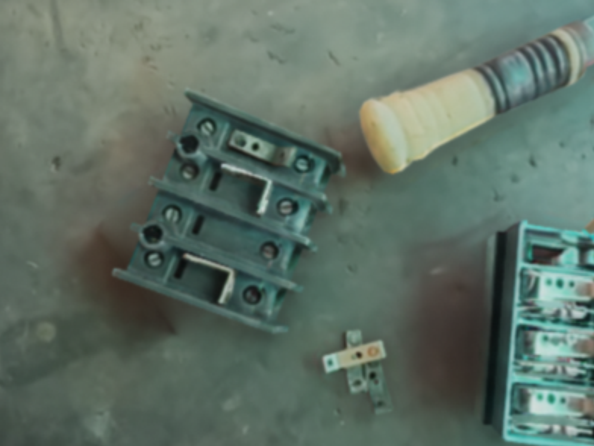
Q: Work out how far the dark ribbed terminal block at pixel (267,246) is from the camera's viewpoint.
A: roughly 216 mm
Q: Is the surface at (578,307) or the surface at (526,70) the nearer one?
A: the surface at (578,307)
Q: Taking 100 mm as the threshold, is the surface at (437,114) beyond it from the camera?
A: yes
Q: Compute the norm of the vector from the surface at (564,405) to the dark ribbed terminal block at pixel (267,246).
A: roughly 139 mm
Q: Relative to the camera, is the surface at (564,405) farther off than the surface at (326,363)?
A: no
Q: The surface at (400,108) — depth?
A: roughly 207 mm
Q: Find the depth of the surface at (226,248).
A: roughly 217 mm
